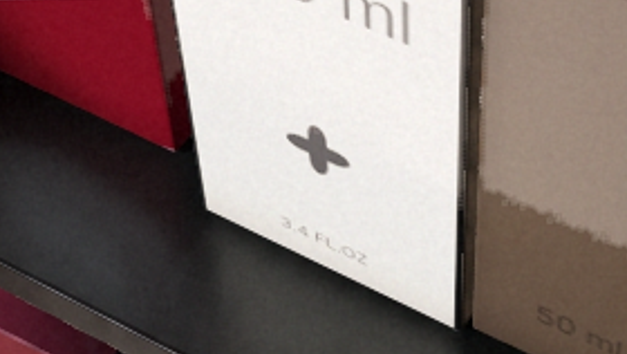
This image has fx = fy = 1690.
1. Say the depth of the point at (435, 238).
34.4 cm
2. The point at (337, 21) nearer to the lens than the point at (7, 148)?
yes
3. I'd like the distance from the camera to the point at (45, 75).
40.9 cm
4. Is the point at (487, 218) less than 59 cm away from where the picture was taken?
yes
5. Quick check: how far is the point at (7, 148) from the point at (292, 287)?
8.1 cm
